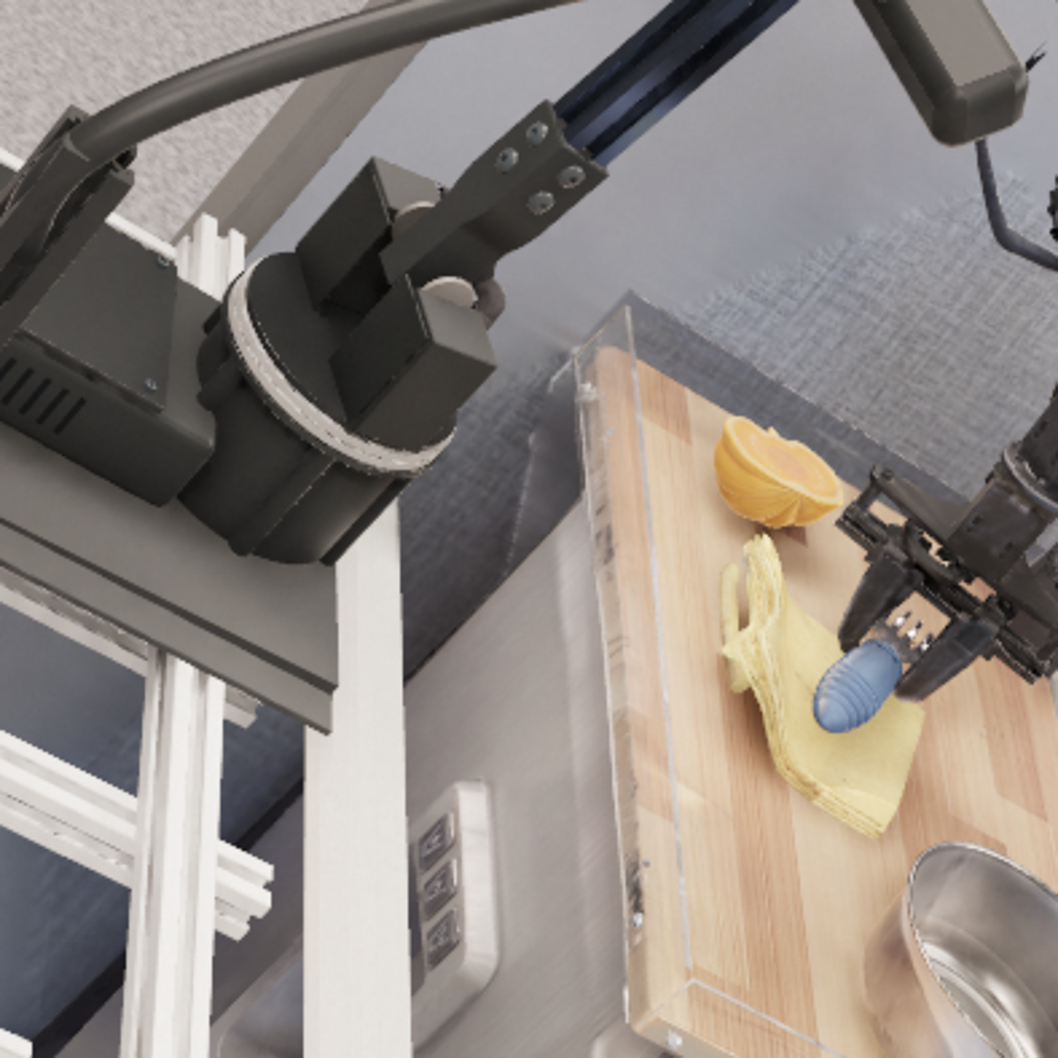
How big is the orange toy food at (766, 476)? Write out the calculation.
Real size ≈ 5.6 cm
Opposite edges: (714, 450), (833, 510)
Size in the image = √((833 − 714)² + (510 − 450)²) = 133 px
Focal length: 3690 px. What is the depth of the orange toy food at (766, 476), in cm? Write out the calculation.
Distance = focal length × real size / size in the image = 3690 × 5.6 / 133 = 155.4 cm
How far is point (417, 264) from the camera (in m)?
1.255
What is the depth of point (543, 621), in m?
1.550
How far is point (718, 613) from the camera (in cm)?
149.4
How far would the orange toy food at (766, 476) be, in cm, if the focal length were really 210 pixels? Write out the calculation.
Distance = focal length × real size / size in the image = 210 × 5.6 / 133 = 8.8 cm
